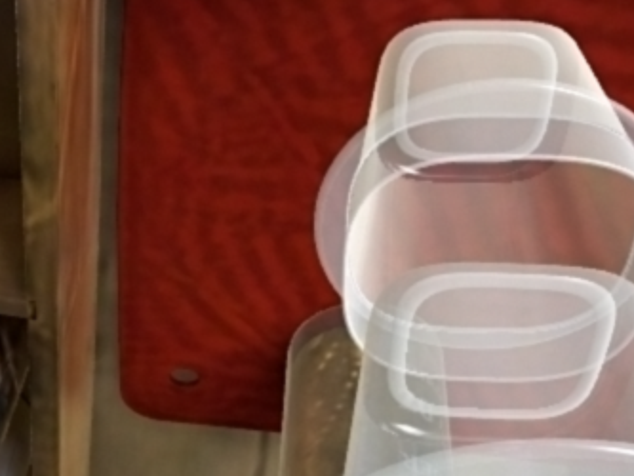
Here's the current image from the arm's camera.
[request] Of point (80, 143) and point (118, 320), is the latter farther from the camera? Yes or no?
[reply] Yes
[request] Estimate how far from the lens point (221, 366) is. Report lengths in centimetres. Answer in a sentence.
[reply] From the lens, point (221, 366) is about 32.3 cm away.
[request] Does point (221, 423) appear closer to the camera than point (170, 229) in this picture? Yes or no?
[reply] No
[request] Camera distance of point (271, 286), in centimetres? Answer in a sentence.
[reply] The depth of point (271, 286) is 29.9 cm.
[request] Let me know the depth of point (16, 252). Report lengths in centimetres. Answer in a sentence.
[reply] The distance between the lens and point (16, 252) is 24.8 cm.
[request] distance from point (170, 229) to point (16, 252), in centimetres? Answer in a sentence.
[reply] A string stretched from point (170, 229) to point (16, 252) would measure 5.0 cm.
